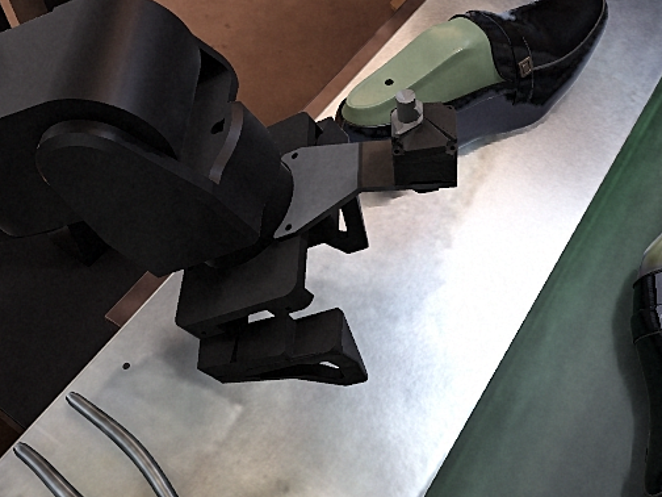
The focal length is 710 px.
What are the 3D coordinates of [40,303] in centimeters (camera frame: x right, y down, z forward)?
(-43.5, 8.1, 106.2)

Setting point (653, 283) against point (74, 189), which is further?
point (653, 283)

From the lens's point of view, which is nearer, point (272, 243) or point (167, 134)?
point (167, 134)

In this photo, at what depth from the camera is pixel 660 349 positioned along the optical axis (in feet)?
1.51

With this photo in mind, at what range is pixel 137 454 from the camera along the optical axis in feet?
1.35

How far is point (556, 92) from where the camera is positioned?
1.843 ft

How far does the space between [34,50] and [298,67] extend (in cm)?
150.8

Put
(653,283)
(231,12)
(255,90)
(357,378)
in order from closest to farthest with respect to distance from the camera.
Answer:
(357,378) → (653,283) → (255,90) → (231,12)

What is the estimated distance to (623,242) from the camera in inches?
21.84

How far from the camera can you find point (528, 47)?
0.53 m

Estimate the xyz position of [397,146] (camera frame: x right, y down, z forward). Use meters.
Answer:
(0.025, -0.039, 0.271)

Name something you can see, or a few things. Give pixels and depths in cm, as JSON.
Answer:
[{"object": "silver pliers", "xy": [142, 456], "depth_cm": 41.2}]

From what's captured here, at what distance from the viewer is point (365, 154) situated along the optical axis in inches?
11.63

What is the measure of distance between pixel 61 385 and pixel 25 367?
0.205ft

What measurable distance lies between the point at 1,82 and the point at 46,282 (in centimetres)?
89.7

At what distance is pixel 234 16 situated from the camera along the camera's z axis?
1.83 metres

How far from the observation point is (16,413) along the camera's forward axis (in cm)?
96.6
